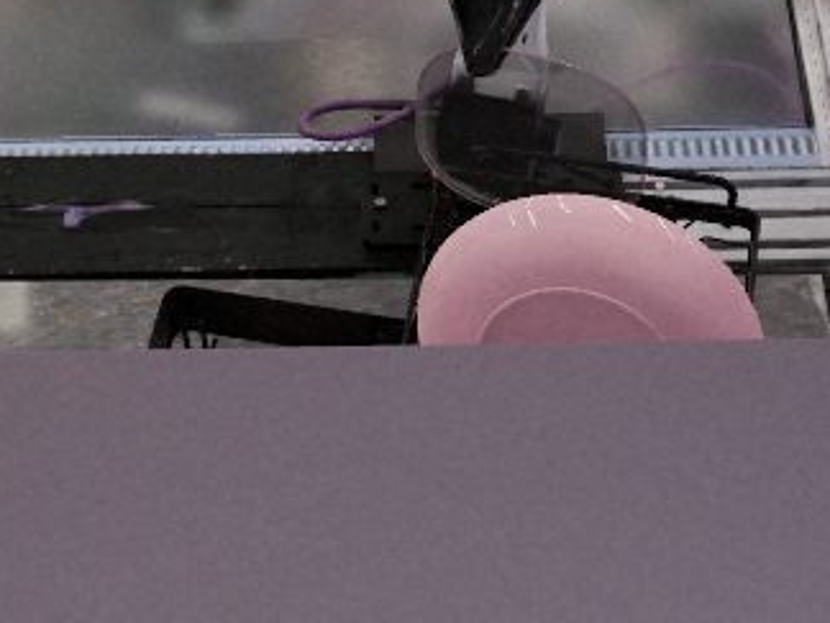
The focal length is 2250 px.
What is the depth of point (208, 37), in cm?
181.6
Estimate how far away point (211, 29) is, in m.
1.820
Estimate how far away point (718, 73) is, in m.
1.791
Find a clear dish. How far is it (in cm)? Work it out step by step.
Position in the image: (531, 132)
Edge pixels: (415, 126), (645, 126)
Size in pixels = 645 - 415 = 230 px
True size ~ 14.0 cm
Distance = focal length * true size / size in pixels = 2250 * 14.0 / 230 = 137.0 cm
